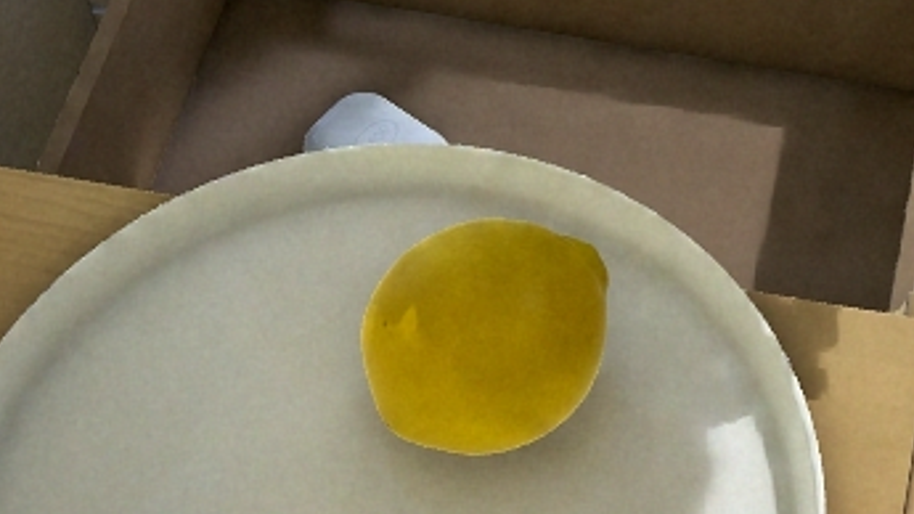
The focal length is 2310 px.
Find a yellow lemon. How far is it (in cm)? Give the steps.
Position in the image: (512, 364)
Opposite edges: (360, 329), (603, 342)
Size in pixels = sqrt((603 - 360)^2 + (342 - 329)^2) = 243 px
Physical size ≈ 7.1 cm
Depth = focal length * physical size / size in pixels = 2310 * 7.1 / 243 = 67.5 cm
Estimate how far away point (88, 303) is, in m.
0.730
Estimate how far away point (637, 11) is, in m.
1.006
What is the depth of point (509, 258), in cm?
67.5
